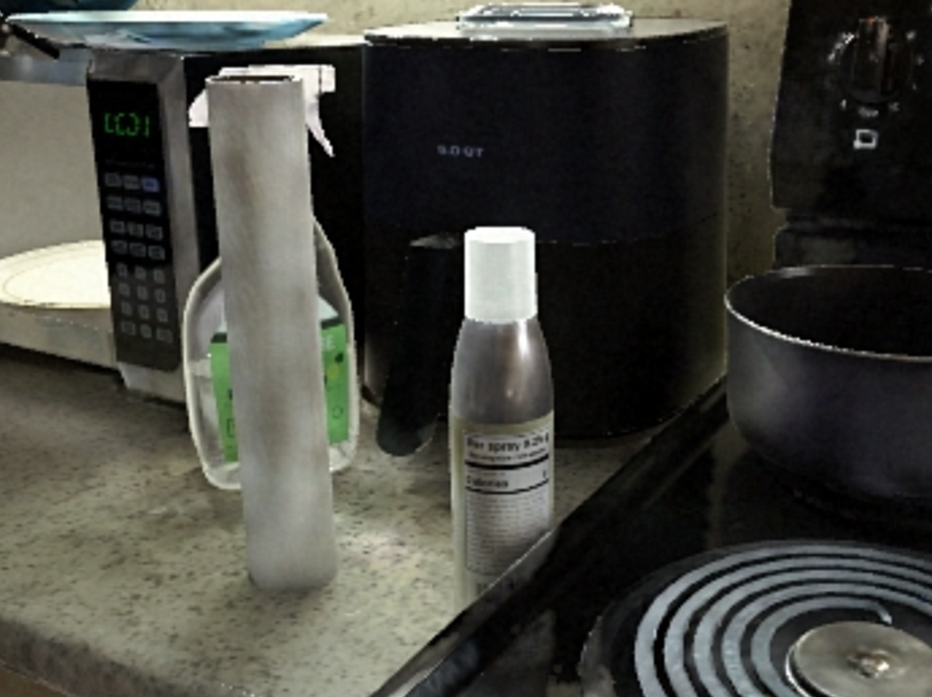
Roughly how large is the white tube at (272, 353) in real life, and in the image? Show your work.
Real size ≈ 28.2 cm
Edge pixels: (254, 76), (289, 593)
Apparent size = √((289 − 254)² + (593 − 76)²) = 518 px
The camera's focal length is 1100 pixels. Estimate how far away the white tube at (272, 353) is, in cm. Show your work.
Depth = focal length × real size / apparent size = 1100 × 28.2 / 518 = 59.9 cm
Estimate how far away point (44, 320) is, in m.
0.928
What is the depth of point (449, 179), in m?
0.768
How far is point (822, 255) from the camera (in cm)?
82.8
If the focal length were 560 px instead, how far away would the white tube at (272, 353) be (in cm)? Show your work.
Depth = focal length × real size / apparent size = 560 × 28.2 / 518 = 30.5 cm
